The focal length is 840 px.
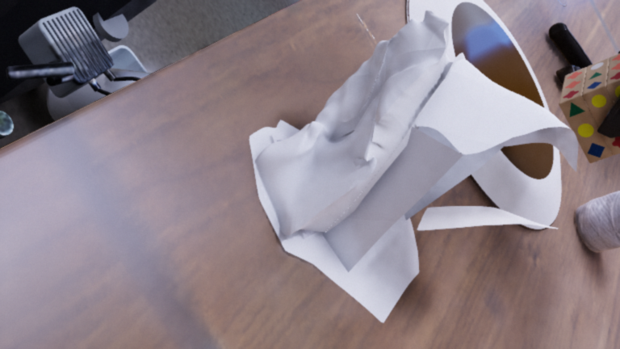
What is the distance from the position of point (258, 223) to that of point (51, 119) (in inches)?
45.59

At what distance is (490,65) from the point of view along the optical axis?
751 mm

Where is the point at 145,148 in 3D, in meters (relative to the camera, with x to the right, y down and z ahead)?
(-0.078, -0.012, 0.397)

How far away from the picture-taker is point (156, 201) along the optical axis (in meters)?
0.39

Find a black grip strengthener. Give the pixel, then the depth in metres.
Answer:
(567, 45), 0.985 metres

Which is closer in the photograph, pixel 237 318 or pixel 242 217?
pixel 237 318

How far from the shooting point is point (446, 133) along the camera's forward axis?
45.7 cm

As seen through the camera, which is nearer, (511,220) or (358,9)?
(511,220)

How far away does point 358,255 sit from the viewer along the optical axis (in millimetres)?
482

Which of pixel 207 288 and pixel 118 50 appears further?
pixel 118 50

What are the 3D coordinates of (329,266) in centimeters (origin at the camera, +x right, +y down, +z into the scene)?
(1.1, 5.2, 47.5)

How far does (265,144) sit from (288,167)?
0.076 feet

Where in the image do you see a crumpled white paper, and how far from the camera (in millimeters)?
[374,153], 450 millimeters

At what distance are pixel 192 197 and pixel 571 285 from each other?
46.2 cm

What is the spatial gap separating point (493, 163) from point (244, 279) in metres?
0.33

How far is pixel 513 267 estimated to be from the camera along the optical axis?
0.67 m

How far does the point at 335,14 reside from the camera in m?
0.60

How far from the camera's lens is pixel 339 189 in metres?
0.45

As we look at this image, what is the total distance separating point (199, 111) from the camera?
0.44 m
